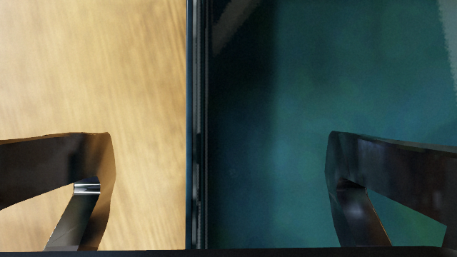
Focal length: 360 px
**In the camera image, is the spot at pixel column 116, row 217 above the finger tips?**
no

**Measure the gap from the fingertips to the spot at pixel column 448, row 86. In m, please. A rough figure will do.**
0.10

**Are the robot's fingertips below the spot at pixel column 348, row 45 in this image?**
yes

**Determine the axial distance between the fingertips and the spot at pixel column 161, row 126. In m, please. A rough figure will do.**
0.03

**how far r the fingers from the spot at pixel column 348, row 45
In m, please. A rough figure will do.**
0.07

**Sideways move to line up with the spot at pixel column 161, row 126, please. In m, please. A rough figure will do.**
0.02 left

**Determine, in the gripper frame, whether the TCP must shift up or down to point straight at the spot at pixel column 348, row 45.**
up

